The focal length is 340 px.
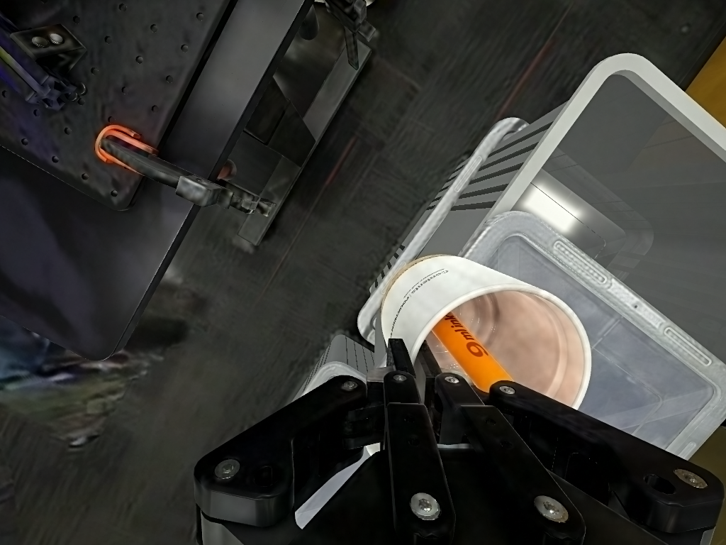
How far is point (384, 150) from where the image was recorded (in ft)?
3.278

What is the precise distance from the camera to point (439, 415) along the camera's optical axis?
12.8 cm

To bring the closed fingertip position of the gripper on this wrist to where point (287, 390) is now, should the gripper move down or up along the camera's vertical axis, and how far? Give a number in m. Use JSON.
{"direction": "down", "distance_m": 0.355}

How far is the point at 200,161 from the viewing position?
28.2cm

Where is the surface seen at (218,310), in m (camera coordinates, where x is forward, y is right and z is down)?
(1.079, -0.463, 0.121)

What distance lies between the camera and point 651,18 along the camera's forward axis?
95.0 cm

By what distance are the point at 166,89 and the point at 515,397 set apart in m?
0.314

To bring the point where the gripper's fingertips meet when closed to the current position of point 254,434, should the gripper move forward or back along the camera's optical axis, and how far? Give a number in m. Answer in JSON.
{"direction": "back", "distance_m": 0.080}

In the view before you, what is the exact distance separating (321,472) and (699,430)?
62.9 centimetres

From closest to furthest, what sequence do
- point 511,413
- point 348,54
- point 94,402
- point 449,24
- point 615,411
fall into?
1. point 511,413
2. point 348,54
3. point 615,411
4. point 449,24
5. point 94,402

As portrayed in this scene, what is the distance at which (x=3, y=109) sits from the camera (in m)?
0.264

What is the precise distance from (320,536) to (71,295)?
0.344 m

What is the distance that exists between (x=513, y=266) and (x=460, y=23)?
0.859 meters

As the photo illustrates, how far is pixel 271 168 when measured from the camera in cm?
100.1

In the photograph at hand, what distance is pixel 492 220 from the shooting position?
41.5 centimetres

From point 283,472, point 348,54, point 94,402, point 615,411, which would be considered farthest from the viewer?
point 94,402

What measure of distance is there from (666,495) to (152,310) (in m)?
1.243

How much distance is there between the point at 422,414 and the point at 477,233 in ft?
1.190

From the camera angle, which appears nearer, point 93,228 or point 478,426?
point 478,426

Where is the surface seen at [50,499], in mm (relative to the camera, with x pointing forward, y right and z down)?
(1195, -1104, 803)

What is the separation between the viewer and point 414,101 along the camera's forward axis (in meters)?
0.976

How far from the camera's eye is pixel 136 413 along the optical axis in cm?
114.0

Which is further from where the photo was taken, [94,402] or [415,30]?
[94,402]

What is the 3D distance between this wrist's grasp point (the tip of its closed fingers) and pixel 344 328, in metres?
0.946

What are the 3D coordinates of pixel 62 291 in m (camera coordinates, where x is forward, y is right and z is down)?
(0.300, -0.267, 0.017)

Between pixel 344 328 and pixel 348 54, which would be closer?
pixel 348 54

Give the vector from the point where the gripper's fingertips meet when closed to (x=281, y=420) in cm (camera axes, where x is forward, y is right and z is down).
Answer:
(-7.3, -4.5, -0.1)
